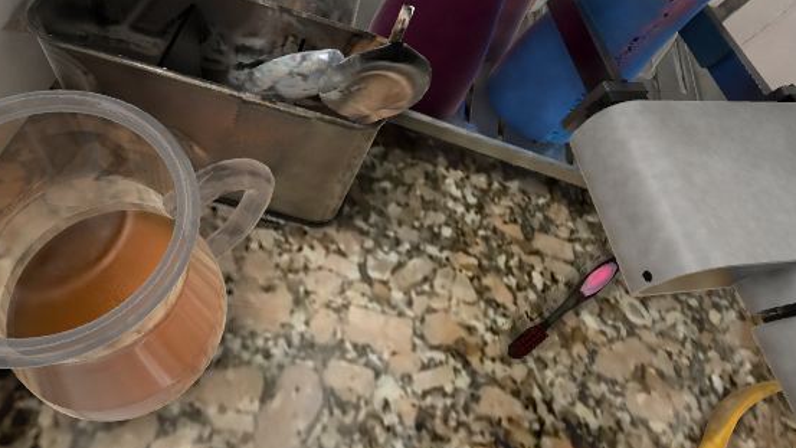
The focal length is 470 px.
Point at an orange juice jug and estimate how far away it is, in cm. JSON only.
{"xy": [6, 195], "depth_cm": 17.0}
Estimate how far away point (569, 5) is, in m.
0.295
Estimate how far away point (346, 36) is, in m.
0.259
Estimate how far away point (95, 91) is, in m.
0.247
